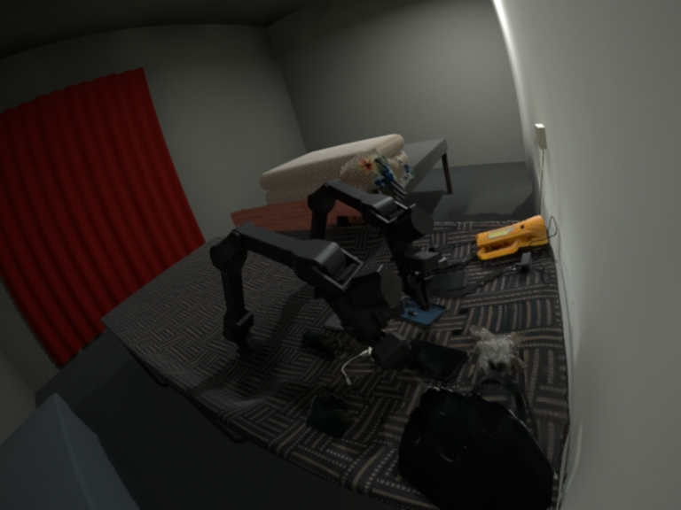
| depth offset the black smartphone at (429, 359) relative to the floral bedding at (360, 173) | -625 millimeters. |
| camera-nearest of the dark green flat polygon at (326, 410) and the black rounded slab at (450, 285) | The dark green flat polygon. |
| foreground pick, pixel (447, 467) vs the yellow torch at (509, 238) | Pixel (447, 467). |
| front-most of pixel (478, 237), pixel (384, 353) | Pixel (384, 353). |
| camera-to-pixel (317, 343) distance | 785 millimeters. |
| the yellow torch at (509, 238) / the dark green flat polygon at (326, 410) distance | 685 millimeters. |
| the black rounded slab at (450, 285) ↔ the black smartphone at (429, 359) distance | 293 millimeters. |
